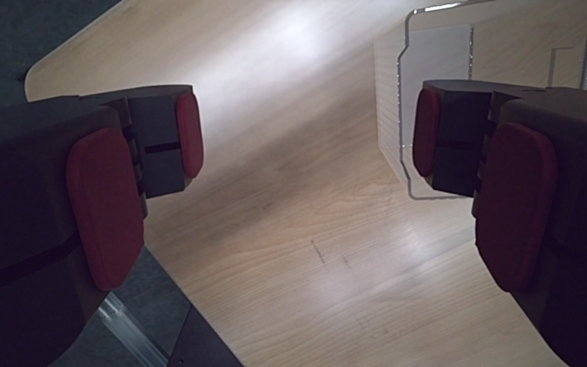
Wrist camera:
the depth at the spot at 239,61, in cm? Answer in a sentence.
The range from the camera to the spot at 239,61 is 28.6 centimetres.
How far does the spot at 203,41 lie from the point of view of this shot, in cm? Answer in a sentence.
Measured from the camera, the spot at 203,41 is 28.2 centimetres away.
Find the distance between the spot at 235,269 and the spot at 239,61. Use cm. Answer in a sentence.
Measured point to point, the spot at 235,269 and the spot at 239,61 are 20.2 centimetres apart.
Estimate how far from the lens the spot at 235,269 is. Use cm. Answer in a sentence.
The camera sees the spot at 235,269 at a depth of 35.5 centimetres.
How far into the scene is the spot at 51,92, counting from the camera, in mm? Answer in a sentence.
From the viewpoint of this photo, the spot at 51,92 is 298 millimetres away.
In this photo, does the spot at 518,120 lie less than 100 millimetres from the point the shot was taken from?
Yes
